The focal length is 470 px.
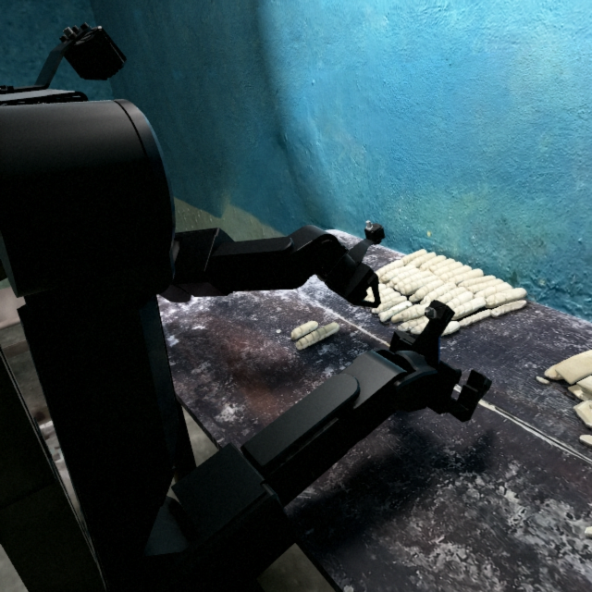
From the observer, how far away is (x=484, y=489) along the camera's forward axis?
1.950 feet

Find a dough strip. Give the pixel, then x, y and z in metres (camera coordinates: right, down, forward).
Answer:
(573, 365), at (0.437, 0.110, 0.746)

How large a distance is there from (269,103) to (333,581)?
1352mm

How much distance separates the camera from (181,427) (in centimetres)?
122.5

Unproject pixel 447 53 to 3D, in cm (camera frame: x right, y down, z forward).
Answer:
(30.2, -48.5, 94.8)

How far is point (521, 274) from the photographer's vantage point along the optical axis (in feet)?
3.25

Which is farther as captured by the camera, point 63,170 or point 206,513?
point 206,513

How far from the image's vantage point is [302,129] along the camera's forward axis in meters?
1.41

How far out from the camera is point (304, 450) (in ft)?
1.65

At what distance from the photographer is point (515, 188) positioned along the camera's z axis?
0.93 m

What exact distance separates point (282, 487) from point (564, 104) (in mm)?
769

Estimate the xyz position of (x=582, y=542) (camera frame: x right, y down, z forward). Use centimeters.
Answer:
(31.7, 27.3, 52.5)

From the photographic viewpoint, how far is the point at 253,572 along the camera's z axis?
18.27 inches

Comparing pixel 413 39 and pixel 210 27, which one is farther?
pixel 210 27

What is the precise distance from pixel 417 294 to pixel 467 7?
0.55 m

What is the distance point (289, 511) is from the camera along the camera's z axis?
588 mm

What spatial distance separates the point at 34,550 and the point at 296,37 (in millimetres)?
1281

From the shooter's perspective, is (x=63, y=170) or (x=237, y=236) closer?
(x=63, y=170)
